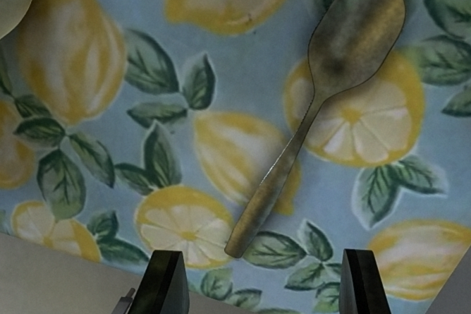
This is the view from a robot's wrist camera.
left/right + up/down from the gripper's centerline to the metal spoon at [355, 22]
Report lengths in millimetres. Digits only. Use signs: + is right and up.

44, 49

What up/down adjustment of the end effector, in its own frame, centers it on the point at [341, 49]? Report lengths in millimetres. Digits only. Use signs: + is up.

34

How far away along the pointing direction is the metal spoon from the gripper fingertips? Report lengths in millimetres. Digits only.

121

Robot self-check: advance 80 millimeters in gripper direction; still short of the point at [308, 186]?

yes

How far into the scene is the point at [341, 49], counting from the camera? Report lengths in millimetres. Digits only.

206

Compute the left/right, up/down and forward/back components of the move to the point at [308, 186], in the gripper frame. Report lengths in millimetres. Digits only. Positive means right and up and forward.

26, -53, 133

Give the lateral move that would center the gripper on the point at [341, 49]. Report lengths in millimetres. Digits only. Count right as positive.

39

